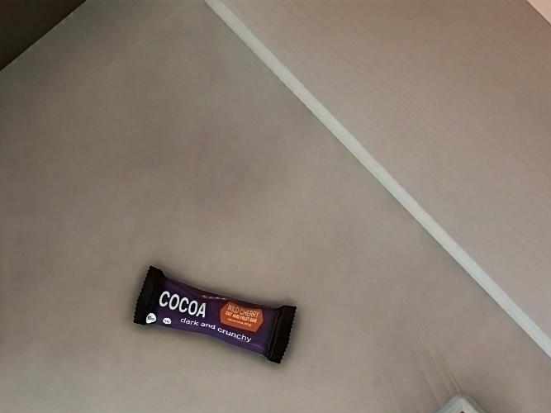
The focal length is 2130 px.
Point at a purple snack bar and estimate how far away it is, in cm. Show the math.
Location: (154, 306)
Edges: (139, 293), (289, 336)
Apparent span = sqrt((289 - 139)**2 + (336 - 293)**2) = 156 px
Physical span ~ 14.4 cm
Distance from the camera = focal length * physical span / apparent span = 2130 * 14.4 / 156 = 196.6 cm
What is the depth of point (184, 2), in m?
2.060
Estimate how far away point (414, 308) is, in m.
1.993
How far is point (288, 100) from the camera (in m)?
2.041
